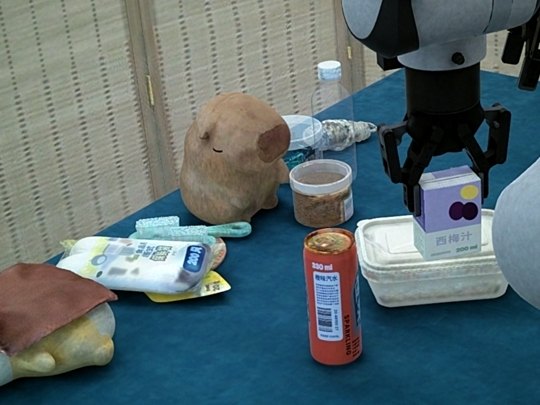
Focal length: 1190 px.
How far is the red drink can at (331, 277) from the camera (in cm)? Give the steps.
Actual span ≈ 15.3 cm
Opposite edges: (329, 228), (335, 367)
Span in the image = sqrt((335 - 329)^2 + (367 - 228)^2) = 139 px
Distance from the camera = focal length * actual span / span in the image = 1190 * 15.3 / 139 = 131.0 cm
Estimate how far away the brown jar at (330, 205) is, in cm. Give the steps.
Actual span ≈ 7.9 cm
Opposite edges: (294, 209), (352, 204)
Span in the image = sqrt((352 - 294)^2 + (209 - 204)^2) = 58 px
Distance from the camera = focal length * actual span / span in the image = 1190 * 7.9 / 58 = 162.1 cm
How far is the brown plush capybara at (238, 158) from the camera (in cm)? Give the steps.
Actual span ≈ 13.9 cm
Opposite edges: (183, 157), (283, 160)
Span in the image = sqrt((283 - 183)^2 + (160 - 157)^2) = 100 px
Distance from the camera = focal length * actual span / span in the image = 1190 * 13.9 / 100 = 165.4 cm
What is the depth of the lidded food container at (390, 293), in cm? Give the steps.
Actual span ≈ 15.8 cm
Opposite edges: (370, 287), (507, 285)
Span in the image = sqrt((507 - 370)^2 + (287 - 285)^2) = 137 px
Distance from the camera = focal length * actual span / span in the image = 1190 * 15.8 / 137 = 137.2 cm
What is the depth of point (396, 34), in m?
1.01
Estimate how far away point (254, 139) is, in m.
1.53
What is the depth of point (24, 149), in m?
2.11
